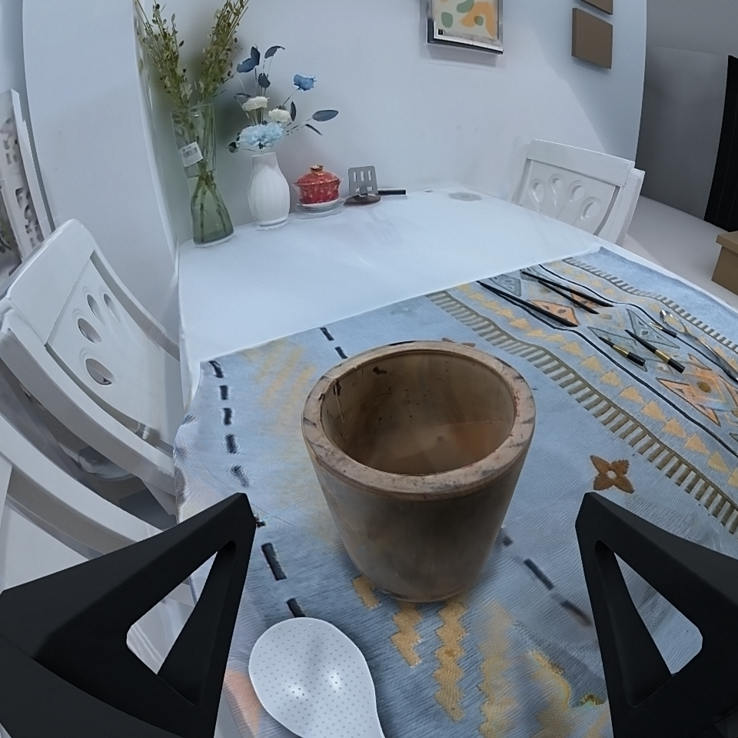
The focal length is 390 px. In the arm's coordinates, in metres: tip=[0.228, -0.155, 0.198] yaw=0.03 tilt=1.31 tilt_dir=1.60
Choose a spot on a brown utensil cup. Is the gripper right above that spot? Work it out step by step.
Brown utensil cup: pixel (453, 430)
Spot straight below the gripper: (414, 626)
Offset right in the picture ~ 0.022 m
Offset up in the picture ~ 0.091 m
Picture right, in the arm's axes = (cos(yaw), sin(yaw)) = (cos(0.03), sin(0.03)) = (1.000, 0.030)
Picture up, in the arm's axes = (-sin(yaw), cos(yaw)) = (-0.030, 1.000)
Move = offset right * picture right + offset up * picture up = 0.022 * (1.000, 0.030) + 0.091 * (-0.030, 1.000) = (0.019, 0.092) m
Target = tip + move = (0.228, -0.155) + (0.019, 0.092) = (0.247, -0.063) m
Length of the move = sqrt(0.019**2 + 0.092**2) = 0.094 m
Lined up (within 0.02 m)? 0.094 >= 0.02, so no
